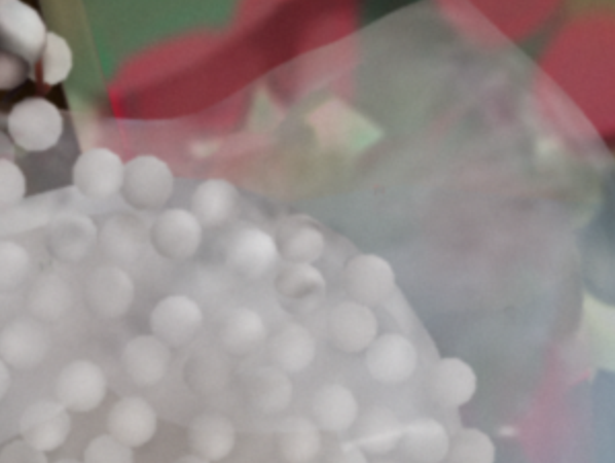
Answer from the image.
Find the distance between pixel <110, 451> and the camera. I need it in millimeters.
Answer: 243 millimeters
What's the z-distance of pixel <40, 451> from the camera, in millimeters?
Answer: 243 millimeters
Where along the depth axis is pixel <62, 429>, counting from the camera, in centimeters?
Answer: 23.8 centimeters
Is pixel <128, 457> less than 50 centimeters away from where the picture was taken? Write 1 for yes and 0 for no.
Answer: 1
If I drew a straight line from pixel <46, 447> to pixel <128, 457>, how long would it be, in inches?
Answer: 0.8 inches
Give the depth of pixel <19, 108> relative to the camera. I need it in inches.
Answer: 9.2 inches
